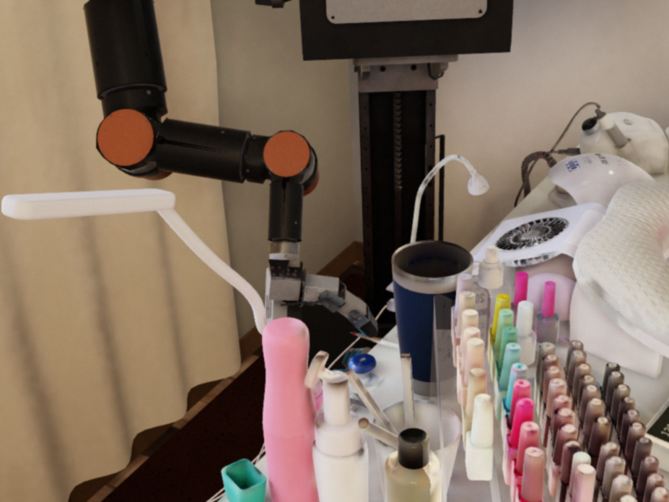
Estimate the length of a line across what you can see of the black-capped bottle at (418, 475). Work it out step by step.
Physical size ≈ 4.8 cm
Endpoints: (384, 475), (442, 475)
Apparent size = 442 - 384 = 58 px
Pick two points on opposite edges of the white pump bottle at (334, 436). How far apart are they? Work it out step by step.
Physical size ≈ 4.5 cm
Endpoints: (314, 439), (362, 433)
Apparent size = sqrt((362 - 314)^2 + (439 - 433)^2) = 48 px
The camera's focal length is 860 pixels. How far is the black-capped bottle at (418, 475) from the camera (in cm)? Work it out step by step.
Depth = focal length * physical size / apparent size = 860 * 4.8 / 58 = 71.2 cm
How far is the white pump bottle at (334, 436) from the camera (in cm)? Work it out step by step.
Depth = focal length * physical size / apparent size = 860 * 4.5 / 48 = 80.6 cm
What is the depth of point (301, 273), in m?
1.090
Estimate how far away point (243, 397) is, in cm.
226.2
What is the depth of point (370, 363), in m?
1.059
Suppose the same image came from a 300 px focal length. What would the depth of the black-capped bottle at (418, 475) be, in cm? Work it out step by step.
Depth = focal length * physical size / apparent size = 300 * 4.8 / 58 = 24.8 cm
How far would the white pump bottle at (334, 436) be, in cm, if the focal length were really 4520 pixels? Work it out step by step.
Depth = focal length * physical size / apparent size = 4520 * 4.5 / 48 = 423.8 cm
